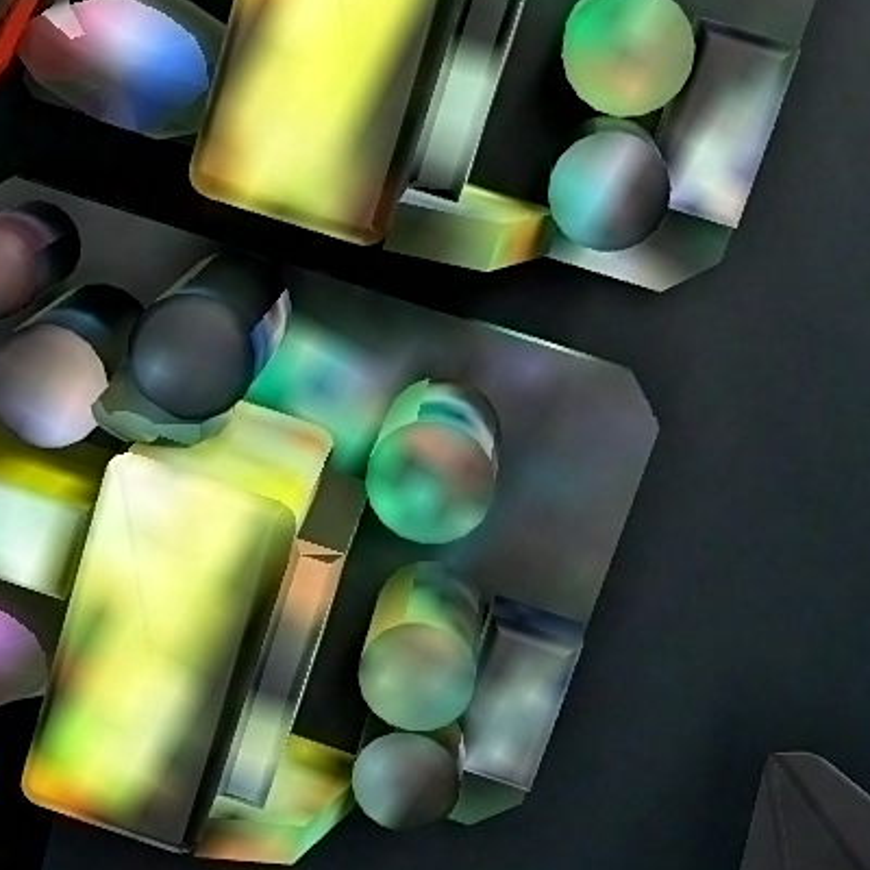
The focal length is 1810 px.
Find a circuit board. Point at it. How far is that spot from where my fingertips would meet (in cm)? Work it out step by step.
Where the fingertips would meet: at (220, 808), depth ≈ 11.2 cm
Circuit board: at (294, 599), depth ≈ 11.2 cm
Forward = object depth - fingertip depth = 11.2 - 11.2 = 0.0 cm
Right of the fingertips ≈ 0.5 cm
Down from the fingertips ≈ -1.3 cm
Straight-line distance = √(forward² + right² + down²) = √(0.0² + 0.5² + (-1.3)²) = 1.4 cm
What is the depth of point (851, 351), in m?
0.12
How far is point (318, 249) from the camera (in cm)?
12.5
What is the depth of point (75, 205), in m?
0.12
